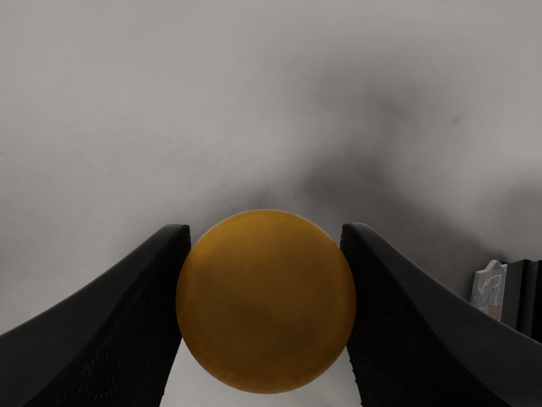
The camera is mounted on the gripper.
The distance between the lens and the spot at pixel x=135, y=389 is 6.3 centimeters.
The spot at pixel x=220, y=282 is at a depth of 7.5 centimeters.
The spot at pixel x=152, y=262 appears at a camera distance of 7.2 centimeters.
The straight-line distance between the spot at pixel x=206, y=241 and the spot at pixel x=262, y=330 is 2.1 centimeters.
